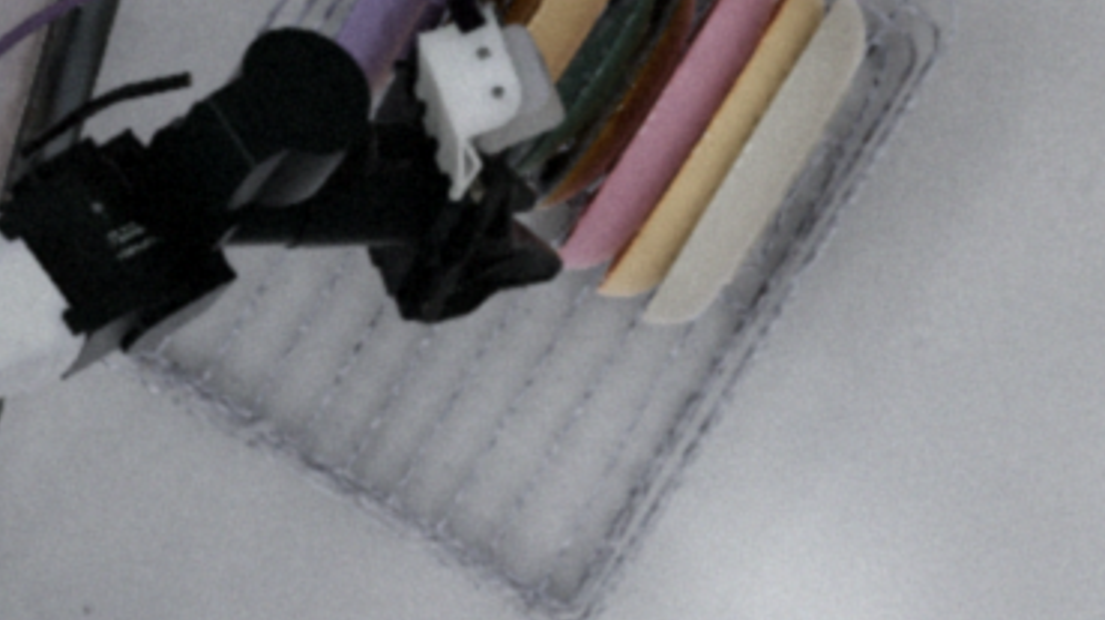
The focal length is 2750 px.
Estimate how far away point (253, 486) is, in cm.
150.4
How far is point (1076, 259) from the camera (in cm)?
155.5
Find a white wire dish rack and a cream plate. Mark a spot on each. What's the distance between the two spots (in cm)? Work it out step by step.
White wire dish rack: pixel (172, 381), depth ≈ 142.3 cm
Cream plate: pixel (825, 79), depth ≈ 134.5 cm
Gap across the image ≈ 36.5 cm
Depth gap = 142.3 − 134.5 = 7.8 cm
Straight-line distance = √(gap across the image² + depth gap²) = √(36.5² + 7.8²) = 37.3 cm
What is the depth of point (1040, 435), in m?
1.550
